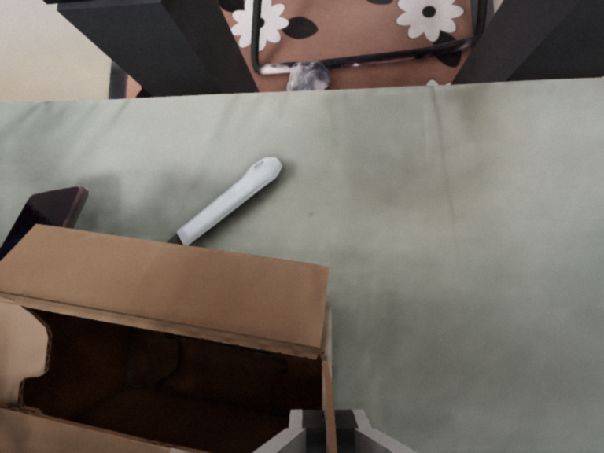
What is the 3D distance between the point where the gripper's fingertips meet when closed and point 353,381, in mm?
166

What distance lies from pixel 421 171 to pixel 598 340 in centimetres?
21.0

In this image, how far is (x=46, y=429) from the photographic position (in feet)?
0.488

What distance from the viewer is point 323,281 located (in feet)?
0.547

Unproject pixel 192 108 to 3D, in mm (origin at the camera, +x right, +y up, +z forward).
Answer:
(-122, 131, 332)

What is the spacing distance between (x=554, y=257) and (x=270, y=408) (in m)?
0.295

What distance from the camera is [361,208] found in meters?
0.296

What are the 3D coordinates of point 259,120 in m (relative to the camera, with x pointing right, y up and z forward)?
(-0.045, 0.114, 0.321)

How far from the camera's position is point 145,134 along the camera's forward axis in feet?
1.100

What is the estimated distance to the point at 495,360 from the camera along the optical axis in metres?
0.266

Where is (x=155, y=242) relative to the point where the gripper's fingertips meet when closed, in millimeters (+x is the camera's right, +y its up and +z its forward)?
(-102, 76, 58)

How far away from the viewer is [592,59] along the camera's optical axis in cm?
42.7

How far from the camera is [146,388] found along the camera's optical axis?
11.45 inches

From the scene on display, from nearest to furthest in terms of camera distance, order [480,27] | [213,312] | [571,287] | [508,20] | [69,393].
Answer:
1. [213,312]
2. [69,393]
3. [571,287]
4. [508,20]
5. [480,27]

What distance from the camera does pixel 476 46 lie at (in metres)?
0.592

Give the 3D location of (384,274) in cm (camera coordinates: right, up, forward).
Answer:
(7.9, -4.6, 28.6)

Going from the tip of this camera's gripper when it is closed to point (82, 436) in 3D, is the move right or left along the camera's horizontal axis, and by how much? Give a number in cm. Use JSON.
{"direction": "left", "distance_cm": 11.9}

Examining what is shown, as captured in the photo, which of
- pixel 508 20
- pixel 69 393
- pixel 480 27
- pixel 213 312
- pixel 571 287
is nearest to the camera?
pixel 213 312

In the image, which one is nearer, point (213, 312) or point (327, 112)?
point (213, 312)

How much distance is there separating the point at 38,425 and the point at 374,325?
241mm

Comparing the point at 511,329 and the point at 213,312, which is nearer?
the point at 213,312

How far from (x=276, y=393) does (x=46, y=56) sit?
4.271 feet

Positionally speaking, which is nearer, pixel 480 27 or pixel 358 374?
pixel 358 374

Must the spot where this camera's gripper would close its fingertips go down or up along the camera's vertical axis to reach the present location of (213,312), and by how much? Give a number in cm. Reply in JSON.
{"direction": "up", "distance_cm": 4.0}

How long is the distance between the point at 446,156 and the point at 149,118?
32.2 cm

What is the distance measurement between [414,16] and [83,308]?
1025 millimetres

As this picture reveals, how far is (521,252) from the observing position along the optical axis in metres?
0.274
